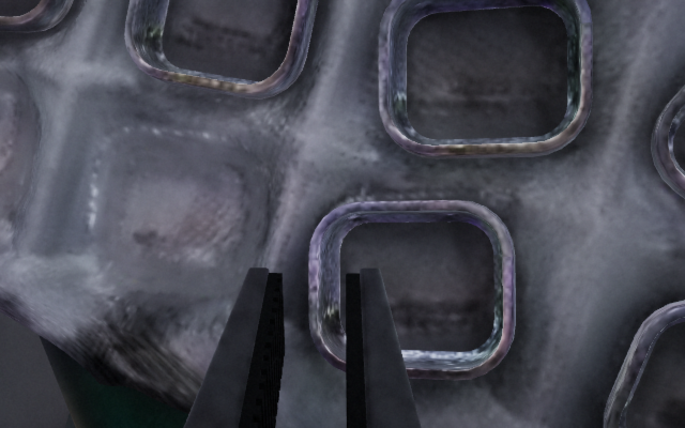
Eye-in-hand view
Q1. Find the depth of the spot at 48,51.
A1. Around 20.8 cm.

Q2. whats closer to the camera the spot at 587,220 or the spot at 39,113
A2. The spot at 587,220.

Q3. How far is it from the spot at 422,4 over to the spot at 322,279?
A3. Around 7.2 cm.

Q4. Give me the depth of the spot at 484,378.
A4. Around 18.0 cm.

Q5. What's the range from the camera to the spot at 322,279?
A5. Around 18.5 cm.

